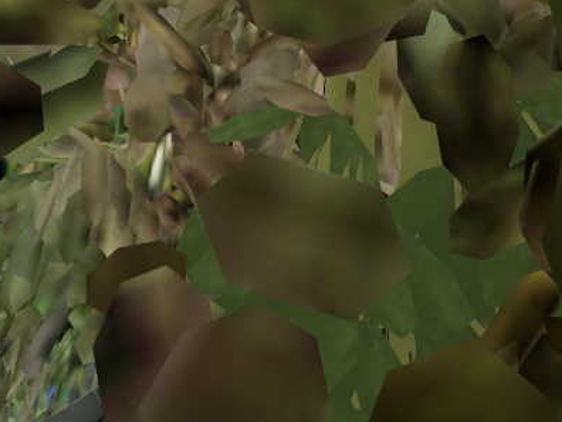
Prompt: Which is further off, the spot at (12, 360) or the spot at (21, 135)?
a: the spot at (21, 135) b: the spot at (12, 360)
Response: b

Prompt: Roughly how far is the spot at (12, 360) from the spot at (77, 219) in the actual scene?
a: 1.5 inches b: 2.1 inches
Response: b

Prompt: For the spot at (332, 37) and the spot at (505, 6), which is farther from the camera?
a: the spot at (332, 37) b: the spot at (505, 6)
Response: b

Prompt: Which lies at the greater depth: the spot at (77, 219) or the spot at (29, 36)?
a: the spot at (29, 36) b: the spot at (77, 219)
Response: b

Prompt: Tell me how far into the scene the spot at (317, 17) sits, measured from the camera.
a: 1.9 inches b: 1.0 inches c: 3.8 inches
Response: a

Prompt: Kindly provide the distance between the spot at (505, 6) and the spot at (317, 17).
a: 6.2 inches b: 2.9 inches
Response: a

